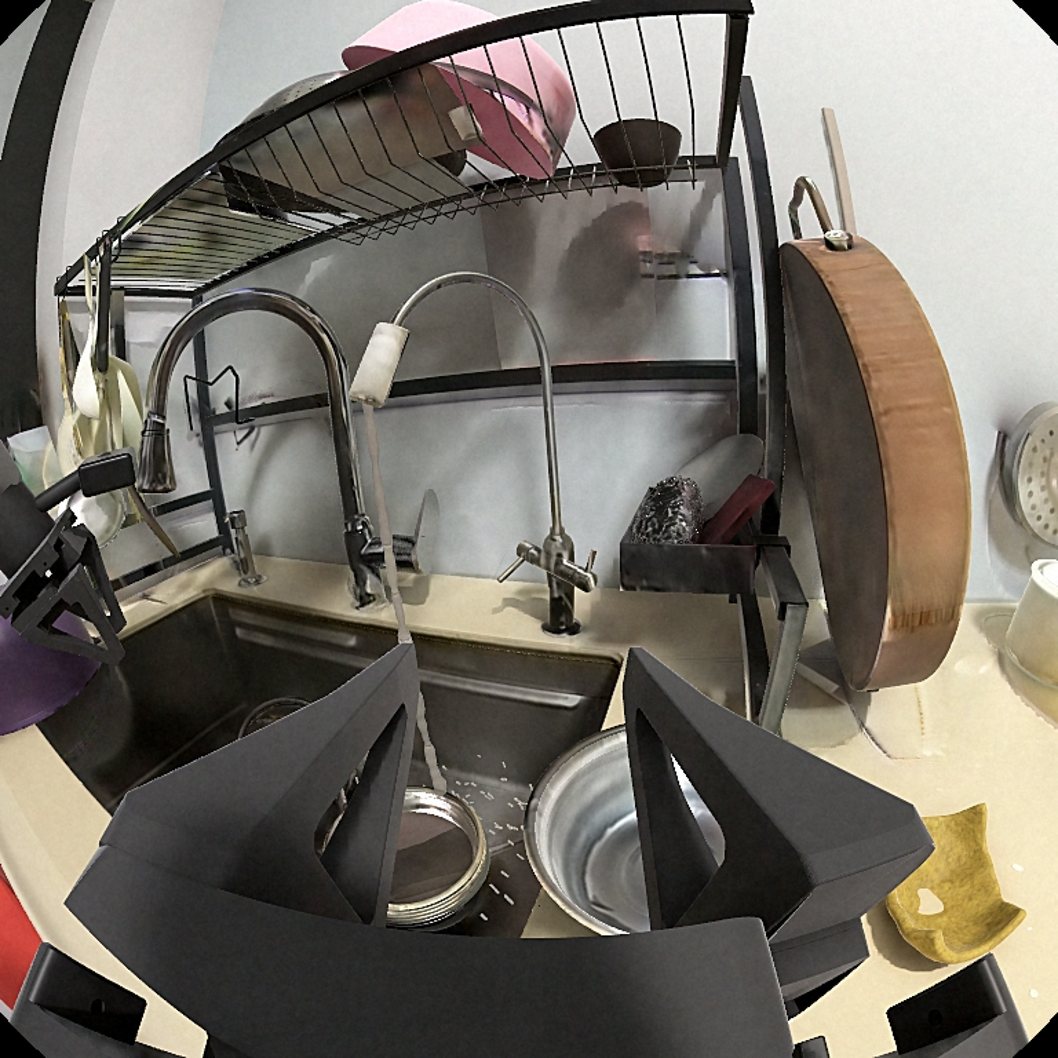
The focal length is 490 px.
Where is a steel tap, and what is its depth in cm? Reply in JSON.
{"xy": [564, 604], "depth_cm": 47.5}
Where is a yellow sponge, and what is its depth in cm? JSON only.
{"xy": [962, 867], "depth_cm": 14.9}
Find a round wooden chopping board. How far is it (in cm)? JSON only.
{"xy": [878, 436], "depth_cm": 17.1}
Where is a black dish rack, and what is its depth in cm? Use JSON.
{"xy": [367, 75], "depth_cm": 22.3}
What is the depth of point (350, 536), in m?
0.528
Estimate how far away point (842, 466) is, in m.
0.250
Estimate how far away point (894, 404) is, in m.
0.166
